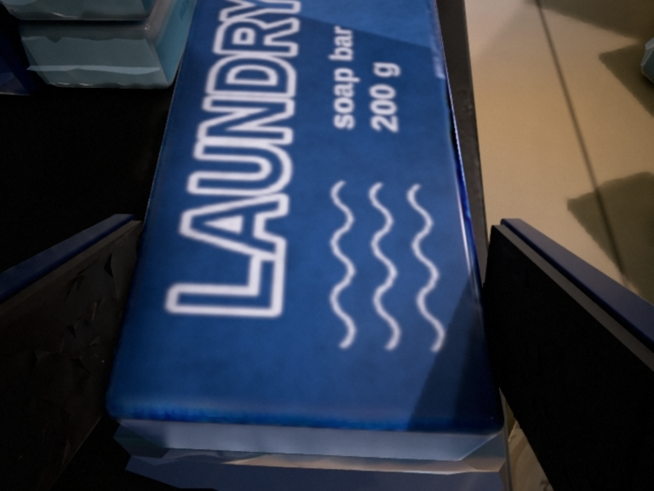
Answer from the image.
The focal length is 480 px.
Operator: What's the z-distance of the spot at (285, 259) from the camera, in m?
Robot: Depth: 0.085 m.
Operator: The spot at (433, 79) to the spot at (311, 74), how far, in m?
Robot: Close to 0.027 m.
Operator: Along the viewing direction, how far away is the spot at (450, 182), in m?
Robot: 0.094 m from the camera.
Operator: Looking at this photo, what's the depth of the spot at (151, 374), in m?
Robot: The spot at (151, 374) sits about 0.075 m away.
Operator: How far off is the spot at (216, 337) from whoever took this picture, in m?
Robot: 0.078 m.
